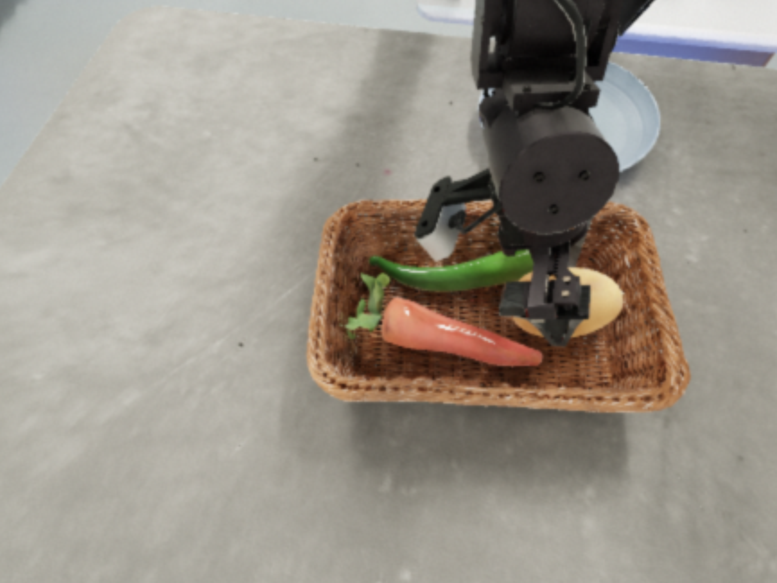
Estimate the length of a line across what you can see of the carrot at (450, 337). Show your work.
Actual span ≈ 13.2 cm
Edge pixels: (384, 316), (532, 365)
Apparent span = √((532 - 384)² + (365 - 316)²) = 156 px
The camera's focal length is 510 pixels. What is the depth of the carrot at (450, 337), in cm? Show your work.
Depth = focal length × actual span / apparent span = 510 × 13.2 / 156 = 43.2 cm
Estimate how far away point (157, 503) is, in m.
0.435
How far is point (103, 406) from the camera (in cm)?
47.8
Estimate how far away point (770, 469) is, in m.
0.413
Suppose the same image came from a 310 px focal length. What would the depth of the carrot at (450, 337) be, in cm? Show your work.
Depth = focal length × actual span / apparent span = 310 × 13.2 / 156 = 26.2 cm
